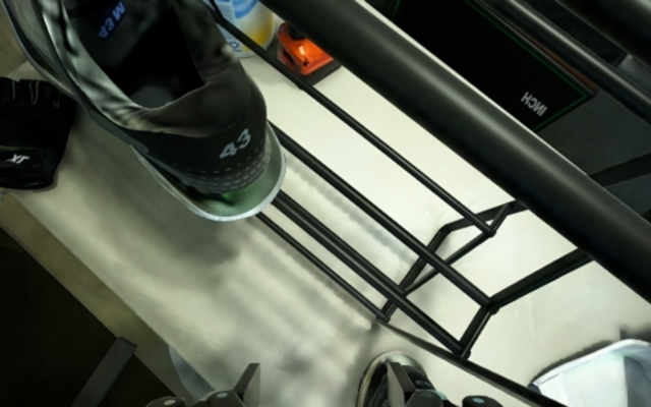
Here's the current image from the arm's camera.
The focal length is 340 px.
The straight-line distance between the black wire rack seen at (506, 141) and the spot at pixel (408, 179) is 0.49 m.
The depth of the black wire rack seen at (506, 141) is 0.05 m.
The spot at pixel (496, 331) lies at roughly 0.49 m from the camera.
